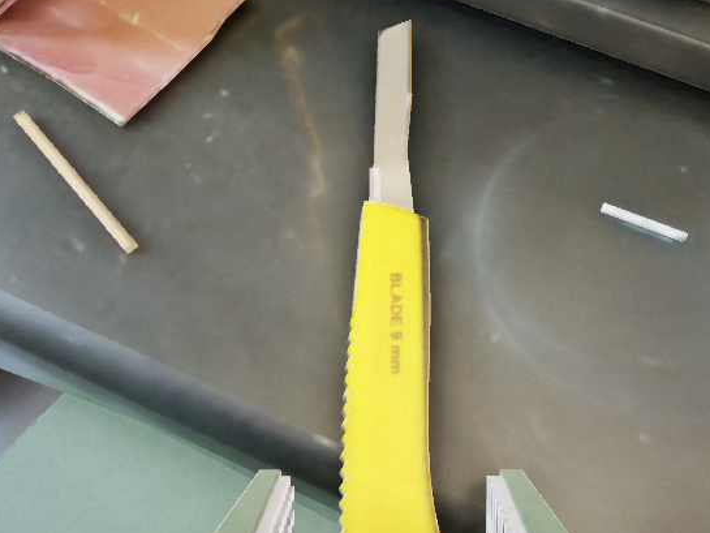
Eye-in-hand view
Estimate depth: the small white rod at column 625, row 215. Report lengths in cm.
21.5
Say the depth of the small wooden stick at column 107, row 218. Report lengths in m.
0.220
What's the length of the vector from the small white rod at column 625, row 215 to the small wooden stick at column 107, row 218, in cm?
14.3
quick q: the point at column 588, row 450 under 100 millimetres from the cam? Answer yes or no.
no
